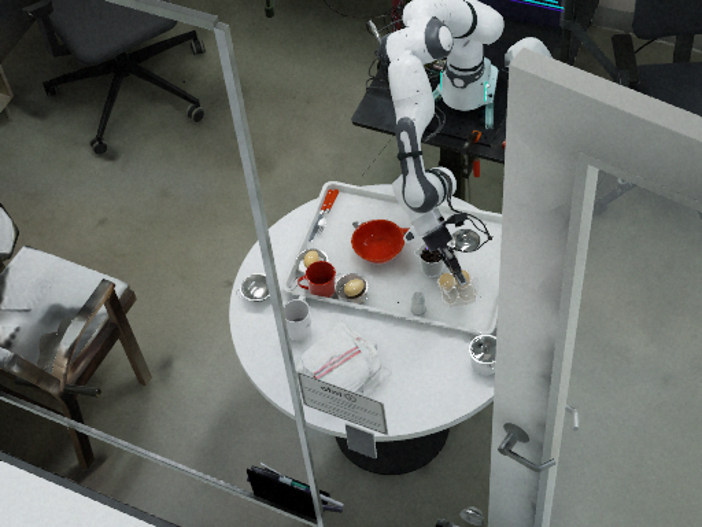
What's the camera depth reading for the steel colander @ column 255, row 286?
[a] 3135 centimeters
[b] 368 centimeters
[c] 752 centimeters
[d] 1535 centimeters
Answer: b
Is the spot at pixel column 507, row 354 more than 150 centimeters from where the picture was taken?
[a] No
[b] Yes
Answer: b
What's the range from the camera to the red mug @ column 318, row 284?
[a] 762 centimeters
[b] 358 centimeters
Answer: b
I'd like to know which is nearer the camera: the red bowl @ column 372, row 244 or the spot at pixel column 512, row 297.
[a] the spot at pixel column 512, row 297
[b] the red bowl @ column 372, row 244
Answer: a
